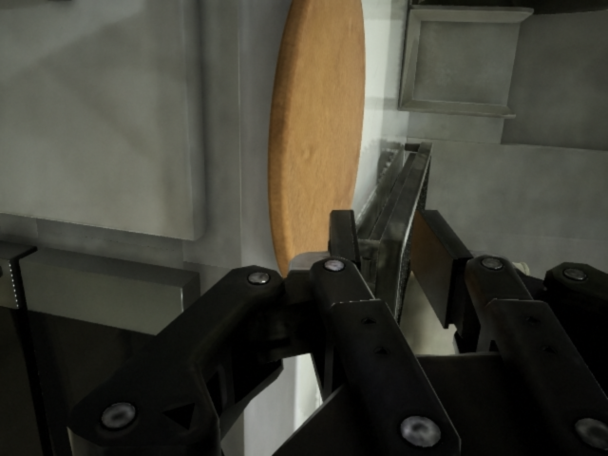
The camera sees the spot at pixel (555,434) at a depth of 7.5 cm.
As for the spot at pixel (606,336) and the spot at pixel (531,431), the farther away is the spot at pixel (606,336).
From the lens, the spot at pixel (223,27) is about 29.6 cm away.
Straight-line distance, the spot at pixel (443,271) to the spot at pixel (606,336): 4.2 cm.
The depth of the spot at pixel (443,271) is 14.2 cm.
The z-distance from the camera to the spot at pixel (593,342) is 12.9 cm.
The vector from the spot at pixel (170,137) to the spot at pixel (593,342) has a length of 25.0 cm.
